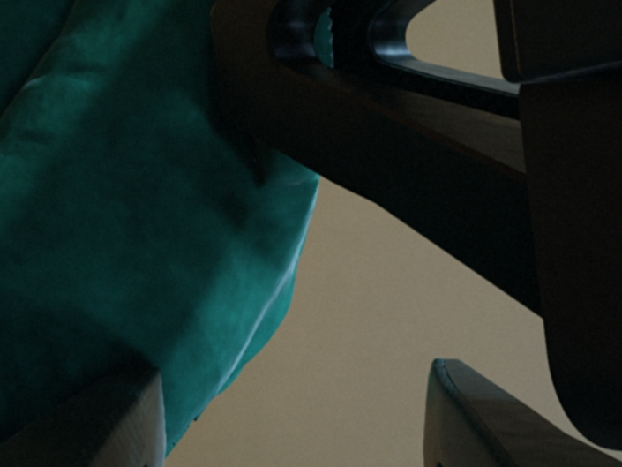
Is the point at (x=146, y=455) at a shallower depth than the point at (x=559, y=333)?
no

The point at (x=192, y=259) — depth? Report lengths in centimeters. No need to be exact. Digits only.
14

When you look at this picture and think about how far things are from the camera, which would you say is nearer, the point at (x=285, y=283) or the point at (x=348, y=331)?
point at (x=285, y=283)

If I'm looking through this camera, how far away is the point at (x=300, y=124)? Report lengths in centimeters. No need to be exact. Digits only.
12

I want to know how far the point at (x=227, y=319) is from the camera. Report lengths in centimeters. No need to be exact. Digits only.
15

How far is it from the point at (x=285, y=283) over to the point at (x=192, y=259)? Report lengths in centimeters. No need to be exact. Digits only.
3

